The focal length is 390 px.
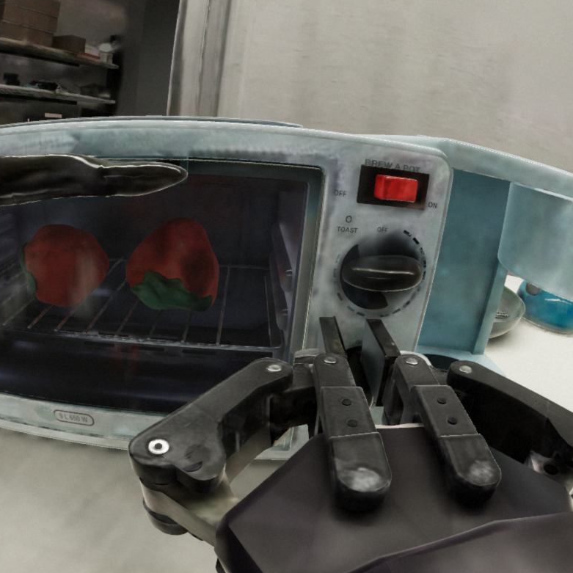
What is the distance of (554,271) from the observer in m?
0.186

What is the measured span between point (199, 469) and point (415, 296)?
0.132 meters

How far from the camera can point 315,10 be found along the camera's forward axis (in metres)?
0.903

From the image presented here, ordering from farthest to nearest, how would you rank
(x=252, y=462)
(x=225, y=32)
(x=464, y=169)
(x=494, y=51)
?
(x=225, y=32), (x=494, y=51), (x=252, y=462), (x=464, y=169)

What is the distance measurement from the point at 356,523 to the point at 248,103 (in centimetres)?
114.4

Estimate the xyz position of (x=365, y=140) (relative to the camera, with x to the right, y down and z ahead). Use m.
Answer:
(0.032, -0.059, 0.148)

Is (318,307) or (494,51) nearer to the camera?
(318,307)

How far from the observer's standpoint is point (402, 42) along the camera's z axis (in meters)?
0.876

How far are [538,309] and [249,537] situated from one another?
56.3 cm

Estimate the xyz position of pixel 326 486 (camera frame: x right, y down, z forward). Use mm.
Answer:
(9, 42, 75)

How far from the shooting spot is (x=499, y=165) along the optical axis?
156 millimetres

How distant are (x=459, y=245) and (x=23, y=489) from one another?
362mm

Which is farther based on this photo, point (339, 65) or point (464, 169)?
point (339, 65)

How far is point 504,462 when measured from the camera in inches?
3.13

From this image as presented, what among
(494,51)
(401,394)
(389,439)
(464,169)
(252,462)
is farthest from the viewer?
(494,51)

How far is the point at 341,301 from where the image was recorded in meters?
0.174

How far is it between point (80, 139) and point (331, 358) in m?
0.130

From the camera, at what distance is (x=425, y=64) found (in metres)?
0.881

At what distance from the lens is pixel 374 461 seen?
0.073m

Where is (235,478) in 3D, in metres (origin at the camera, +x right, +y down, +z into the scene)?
(-0.031, 0.121, 0.224)

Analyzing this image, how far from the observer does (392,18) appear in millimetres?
859

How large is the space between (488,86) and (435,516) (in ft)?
3.614

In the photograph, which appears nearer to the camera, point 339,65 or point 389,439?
point 389,439
